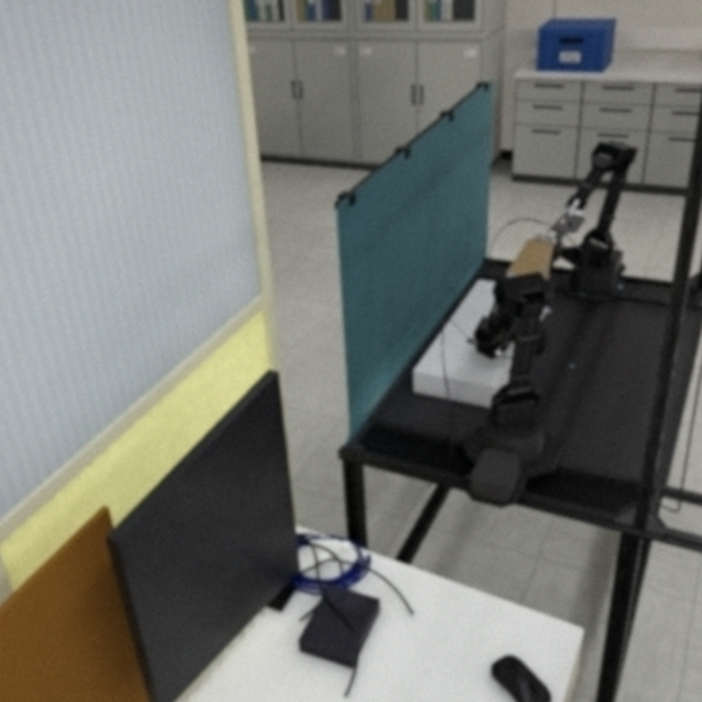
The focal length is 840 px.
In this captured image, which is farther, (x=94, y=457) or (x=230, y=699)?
(x=230, y=699)

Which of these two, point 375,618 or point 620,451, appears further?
point 620,451

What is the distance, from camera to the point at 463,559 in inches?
106.57

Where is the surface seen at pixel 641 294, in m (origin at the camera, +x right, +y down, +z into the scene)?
(0.881, -0.173, 2.619)

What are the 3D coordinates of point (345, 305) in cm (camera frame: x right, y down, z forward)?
(-1.4, -10.2, 187.1)

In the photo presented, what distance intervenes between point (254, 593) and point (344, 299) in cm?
66.8

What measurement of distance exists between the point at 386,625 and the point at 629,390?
37.37 inches

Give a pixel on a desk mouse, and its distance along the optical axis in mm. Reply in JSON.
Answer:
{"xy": [516, 668], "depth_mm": 1480}

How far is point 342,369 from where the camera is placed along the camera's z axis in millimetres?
3716

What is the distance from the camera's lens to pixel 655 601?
2538mm

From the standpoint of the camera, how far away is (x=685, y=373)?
7.267ft

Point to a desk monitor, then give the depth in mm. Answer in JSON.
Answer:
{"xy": [229, 518], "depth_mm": 1388}

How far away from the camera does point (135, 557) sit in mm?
1156

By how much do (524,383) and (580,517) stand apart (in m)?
0.302

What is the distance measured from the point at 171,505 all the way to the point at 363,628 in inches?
21.21

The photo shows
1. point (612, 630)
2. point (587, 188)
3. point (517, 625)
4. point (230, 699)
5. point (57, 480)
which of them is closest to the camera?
point (57, 480)

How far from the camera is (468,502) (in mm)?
2937

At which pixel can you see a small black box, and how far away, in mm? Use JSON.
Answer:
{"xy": [325, 640], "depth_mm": 1546}

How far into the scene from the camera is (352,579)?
168.7 centimetres

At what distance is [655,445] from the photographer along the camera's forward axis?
5.341 feet
